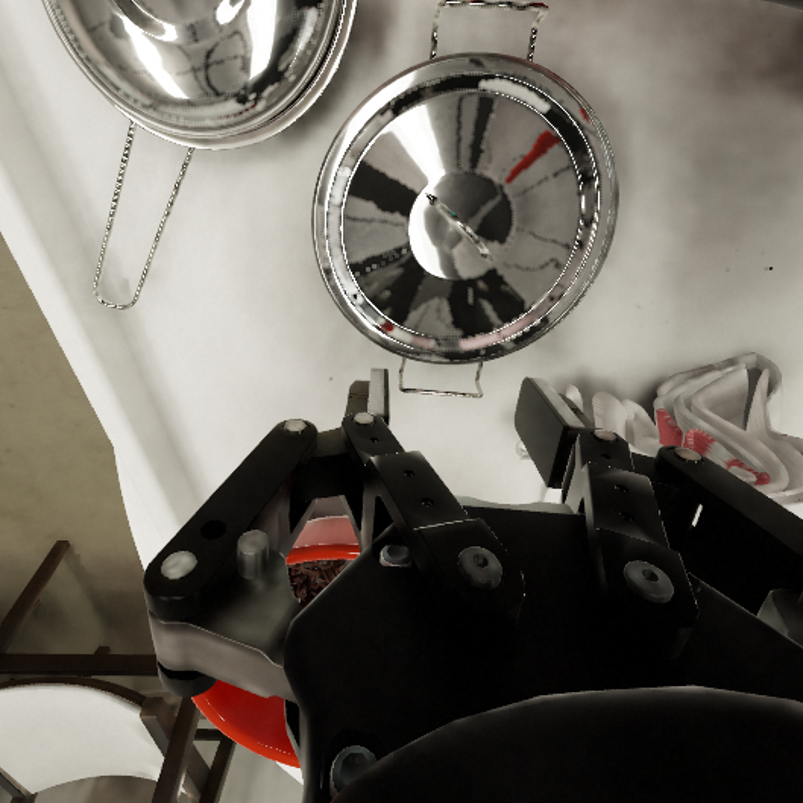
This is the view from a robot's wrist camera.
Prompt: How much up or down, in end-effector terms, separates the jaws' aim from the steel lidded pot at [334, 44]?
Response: The steel lidded pot at [334, 44] is 0.11 m up.

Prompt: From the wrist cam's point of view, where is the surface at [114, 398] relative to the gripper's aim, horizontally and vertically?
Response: Move 0.14 m to the left and 0.01 m down to align with the surface at [114, 398].

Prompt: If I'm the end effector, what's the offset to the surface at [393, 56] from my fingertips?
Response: 0.02 m to the left, 0.12 m up and 0.04 m forward from the fingertips.

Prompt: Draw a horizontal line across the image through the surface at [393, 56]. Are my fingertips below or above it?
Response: The fingertips appear below the surface at [393, 56] in the image.

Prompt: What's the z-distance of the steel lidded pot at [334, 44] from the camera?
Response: I'd estimate 0.14 m.

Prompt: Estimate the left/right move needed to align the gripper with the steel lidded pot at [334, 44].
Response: From here, 0.04 m to the left.

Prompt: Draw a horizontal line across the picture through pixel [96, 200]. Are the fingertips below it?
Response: Yes.

